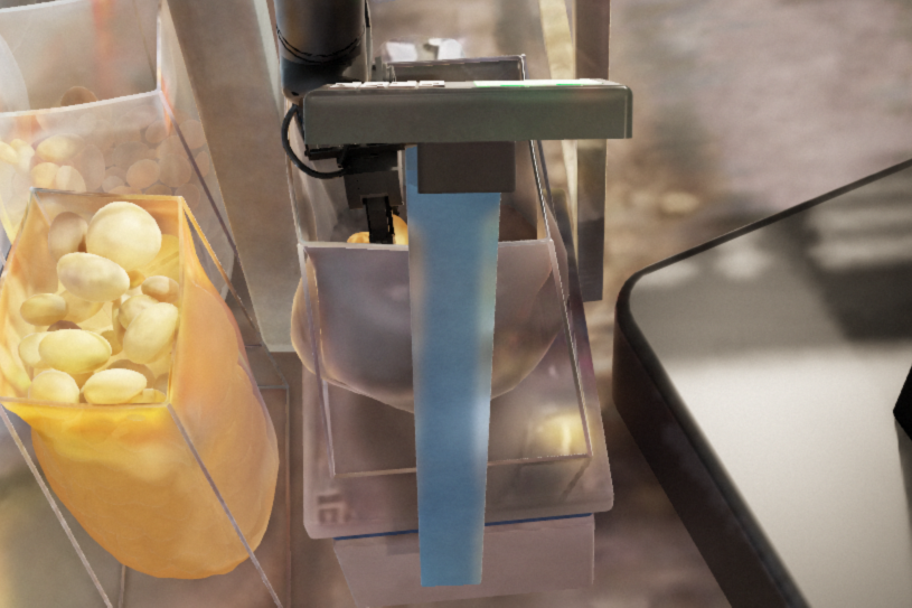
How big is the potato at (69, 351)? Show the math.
Real size: about 7.8 cm
Edge pixels: (38, 351), (111, 351)
Size in the image = 111 - 38 = 73 px
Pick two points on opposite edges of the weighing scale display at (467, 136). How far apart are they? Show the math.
Real size: about 21.8 cm
Edge pixels: (304, 139), (632, 134)
Size in the image = sqrt((632 - 304)^2 + (139 - 134)^2) = 328 px
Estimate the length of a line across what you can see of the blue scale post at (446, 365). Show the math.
Real size: about 6.9 cm
Edge pixels: (413, 367), (492, 364)
Size in the image = sqrt((492 - 413)^2 + (367 - 364)^2) = 79 px
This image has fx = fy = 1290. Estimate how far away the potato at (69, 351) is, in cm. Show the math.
Distance = focal length * real size / size in the image = 1290 * 7.8 / 73 = 137.8 cm
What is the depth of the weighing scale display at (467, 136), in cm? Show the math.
Distance = focal length * real size / size in the image = 1290 * 21.8 / 328 = 85.7 cm
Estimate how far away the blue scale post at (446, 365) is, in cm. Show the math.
Distance = focal length * real size / size in the image = 1290 * 6.9 / 79 = 112.7 cm
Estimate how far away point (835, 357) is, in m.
1.496
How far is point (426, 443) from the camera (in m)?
1.236
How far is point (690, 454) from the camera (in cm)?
148.5
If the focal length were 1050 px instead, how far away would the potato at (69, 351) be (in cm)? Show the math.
Distance = focal length * real size / size in the image = 1050 * 7.8 / 73 = 112.2 cm
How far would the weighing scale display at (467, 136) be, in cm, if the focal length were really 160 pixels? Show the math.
Distance = focal length * real size / size in the image = 160 * 21.8 / 328 = 10.6 cm
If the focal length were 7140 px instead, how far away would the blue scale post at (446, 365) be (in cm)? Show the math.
Distance = focal length * real size / size in the image = 7140 * 6.9 / 79 = 623.6 cm
